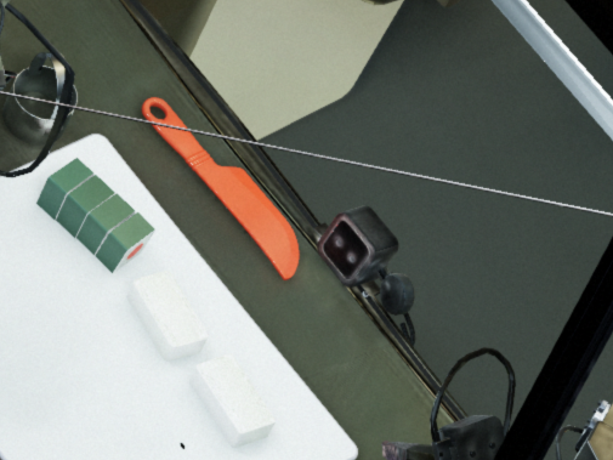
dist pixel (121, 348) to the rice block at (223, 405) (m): 0.1
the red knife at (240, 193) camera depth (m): 4.5
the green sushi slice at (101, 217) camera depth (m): 4.4
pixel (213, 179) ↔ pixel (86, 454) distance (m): 0.3
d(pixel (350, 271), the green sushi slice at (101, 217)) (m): 0.2
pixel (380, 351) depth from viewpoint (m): 4.4
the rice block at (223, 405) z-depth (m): 4.3
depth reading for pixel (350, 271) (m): 4.5
